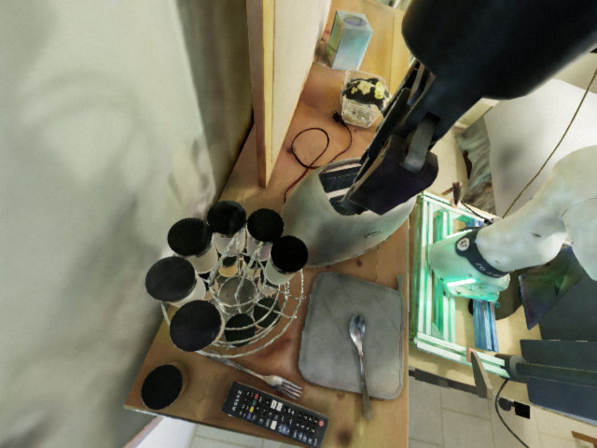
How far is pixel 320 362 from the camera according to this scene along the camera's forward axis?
419 millimetres

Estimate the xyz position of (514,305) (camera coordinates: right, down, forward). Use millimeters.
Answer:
(676, 256, 705)

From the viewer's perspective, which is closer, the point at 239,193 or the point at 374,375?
the point at 374,375

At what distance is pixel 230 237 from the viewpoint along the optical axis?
0.864 ft

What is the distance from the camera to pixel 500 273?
0.52 meters

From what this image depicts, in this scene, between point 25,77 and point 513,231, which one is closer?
point 25,77

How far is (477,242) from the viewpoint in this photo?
540 mm

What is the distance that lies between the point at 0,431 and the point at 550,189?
0.80 meters

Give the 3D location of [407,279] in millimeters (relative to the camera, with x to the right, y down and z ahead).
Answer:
(259, 132, 537)

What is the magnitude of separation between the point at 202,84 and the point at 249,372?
0.48 metres

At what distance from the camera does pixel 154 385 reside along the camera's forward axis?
33.8 centimetres

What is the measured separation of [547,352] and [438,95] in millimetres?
865

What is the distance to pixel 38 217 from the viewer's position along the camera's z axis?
0.17m

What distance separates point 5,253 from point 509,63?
1.015ft

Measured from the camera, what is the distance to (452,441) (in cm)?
118.5

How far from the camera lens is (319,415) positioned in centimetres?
37.6

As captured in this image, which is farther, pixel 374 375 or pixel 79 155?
pixel 374 375
